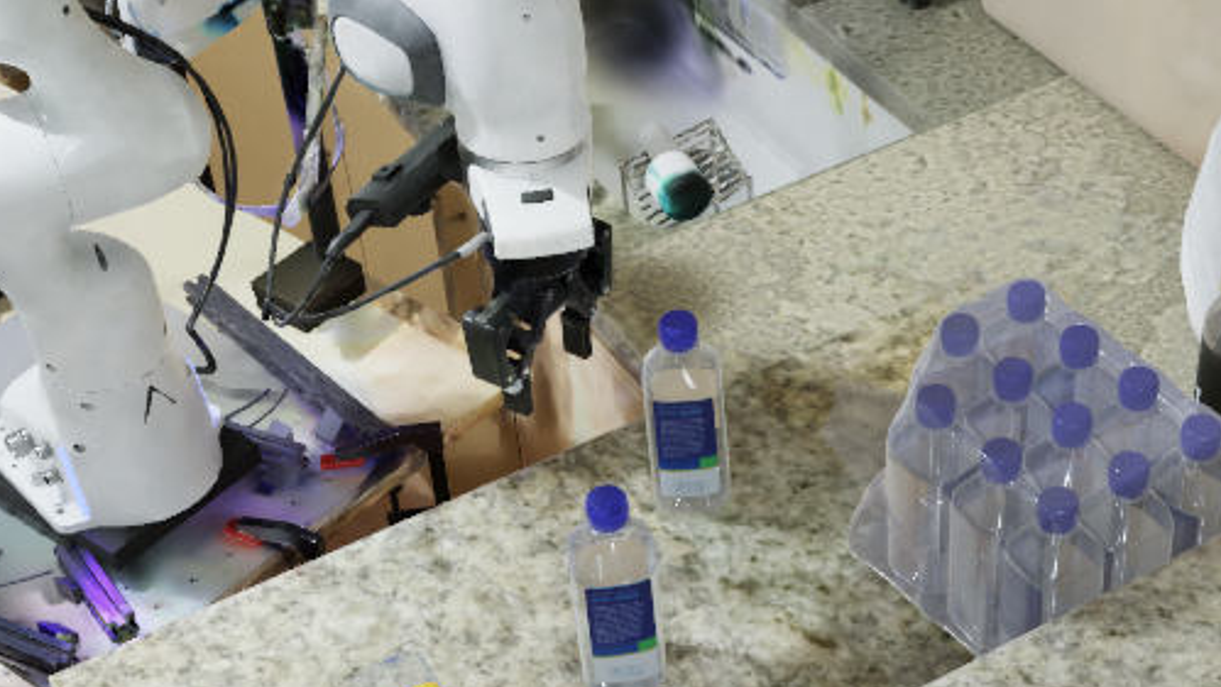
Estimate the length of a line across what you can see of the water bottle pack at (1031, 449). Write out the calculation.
Actual size ≈ 28.9 cm
Edges: (847, 544), (1169, 379)
Apparent size = √((1169 - 847)² + (544 - 379)²) = 362 px
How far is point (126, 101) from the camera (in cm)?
173.8
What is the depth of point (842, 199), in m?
2.147
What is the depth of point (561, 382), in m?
2.321
